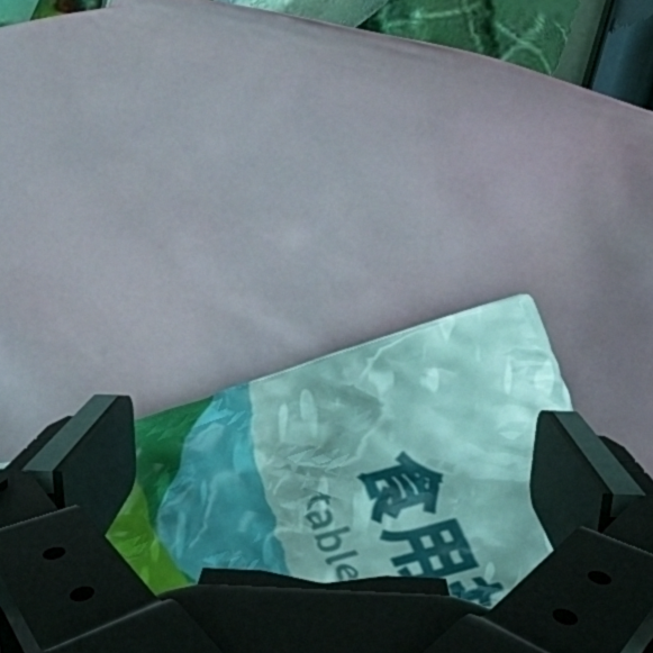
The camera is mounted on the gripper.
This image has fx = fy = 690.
Checking: how far is the surface at (x=427, y=515) from my camera right now? [centimetres]
19.3 centimetres

Checking: how far is the surface at (x=134, y=554) from my camera right now? [centimetres]
18.7 centimetres

Checking: how far is the surface at (x=461, y=463) from my camera right now? [centimetres]
19.3 centimetres

